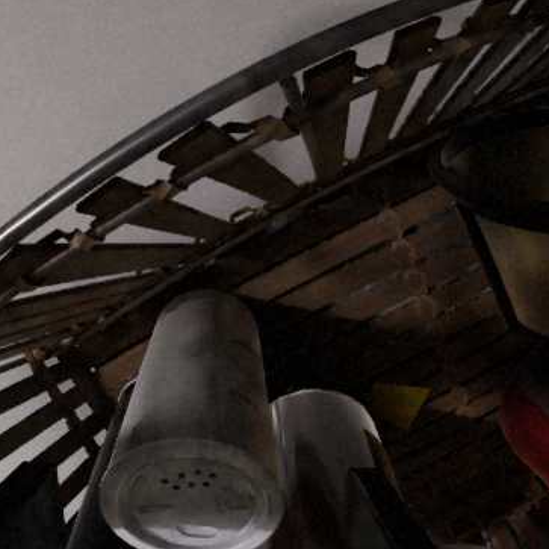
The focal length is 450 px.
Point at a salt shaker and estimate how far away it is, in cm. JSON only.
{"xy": [204, 368], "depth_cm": 11.2}
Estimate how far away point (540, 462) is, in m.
0.15
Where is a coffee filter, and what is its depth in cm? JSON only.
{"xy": [528, 179], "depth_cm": 14.2}
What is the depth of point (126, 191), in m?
0.07
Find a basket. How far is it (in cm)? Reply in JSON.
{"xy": [248, 171], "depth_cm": 9.4}
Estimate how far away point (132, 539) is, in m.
0.10
